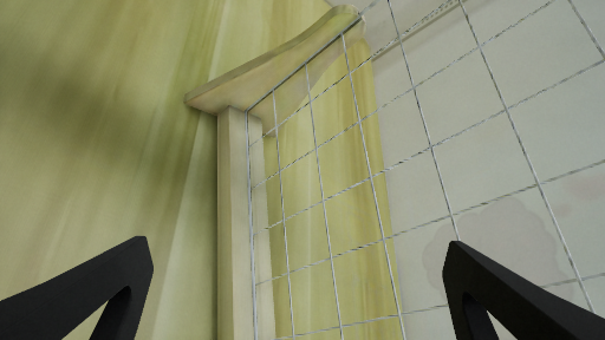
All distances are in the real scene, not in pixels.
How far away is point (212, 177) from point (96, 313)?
0.556ft

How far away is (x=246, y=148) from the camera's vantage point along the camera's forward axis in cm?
42.5

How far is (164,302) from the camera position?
322 mm

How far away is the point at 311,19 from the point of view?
0.73 metres

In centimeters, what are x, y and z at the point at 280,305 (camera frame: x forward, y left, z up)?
(40.6, 2.3, -14.4)

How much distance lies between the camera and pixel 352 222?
1.825ft

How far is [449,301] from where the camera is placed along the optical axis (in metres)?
0.11

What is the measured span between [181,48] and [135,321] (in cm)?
40.7

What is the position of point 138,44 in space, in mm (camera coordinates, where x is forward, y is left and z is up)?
(413, 177, 136)

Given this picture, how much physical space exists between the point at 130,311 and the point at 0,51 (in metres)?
0.32

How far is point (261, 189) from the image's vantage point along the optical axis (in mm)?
416

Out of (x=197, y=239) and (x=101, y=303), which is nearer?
(x=101, y=303)

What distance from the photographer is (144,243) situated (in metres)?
0.11

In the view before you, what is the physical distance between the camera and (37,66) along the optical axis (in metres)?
0.33

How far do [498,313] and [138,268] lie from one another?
0.09m

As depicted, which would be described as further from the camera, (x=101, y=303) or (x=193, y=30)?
(x=193, y=30)

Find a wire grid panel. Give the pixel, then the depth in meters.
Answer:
(442,306), 0.225 meters

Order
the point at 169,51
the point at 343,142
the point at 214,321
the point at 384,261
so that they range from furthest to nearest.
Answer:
the point at 343,142, the point at 384,261, the point at 169,51, the point at 214,321
